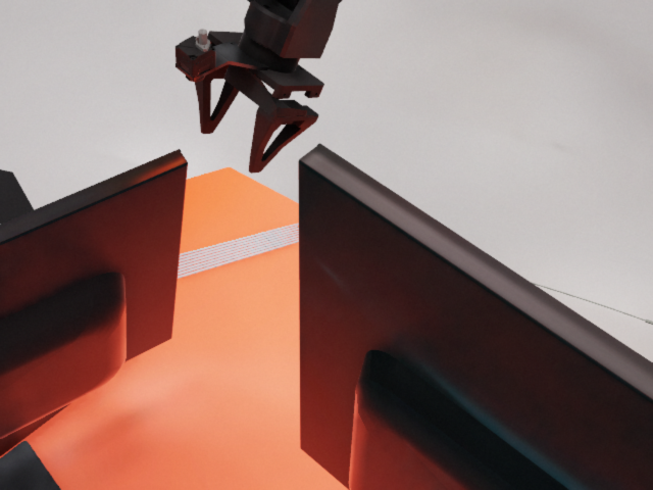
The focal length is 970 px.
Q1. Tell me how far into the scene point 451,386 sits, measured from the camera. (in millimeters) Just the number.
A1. 562

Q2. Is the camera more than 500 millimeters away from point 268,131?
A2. yes

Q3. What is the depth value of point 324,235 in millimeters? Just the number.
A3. 565

